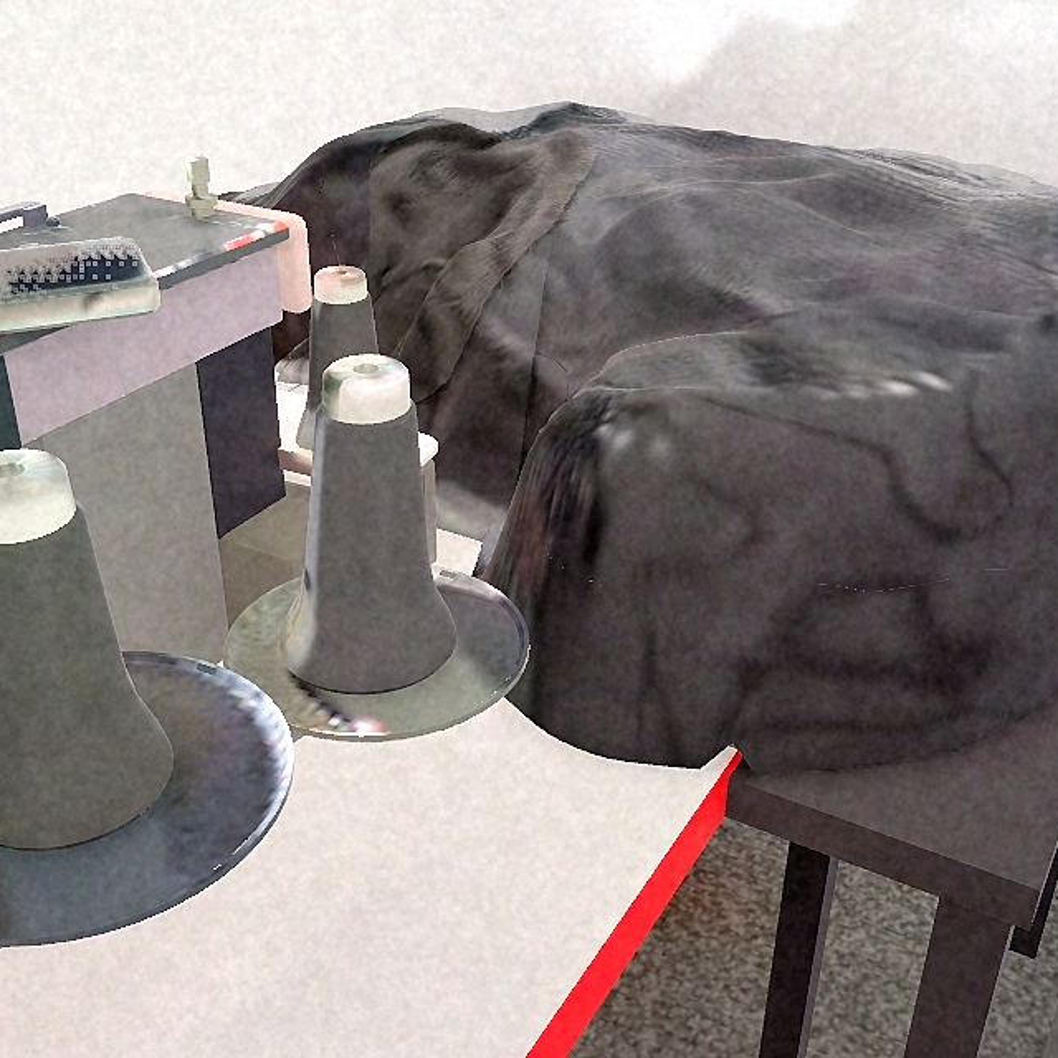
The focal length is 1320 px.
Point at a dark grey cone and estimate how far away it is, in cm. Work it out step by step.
Position in the image: (28, 619)
Edges: (59, 459), (64, 847)
Apparent span = √((64 − 59)² + (847 − 459)²) = 388 px
Real span ≈ 11.2 cm
Distance = focal length × real span / apparent span = 1320 × 11.2 / 388 = 38.1 cm
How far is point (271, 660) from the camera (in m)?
0.496
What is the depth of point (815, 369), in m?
0.704
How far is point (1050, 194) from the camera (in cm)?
86.7
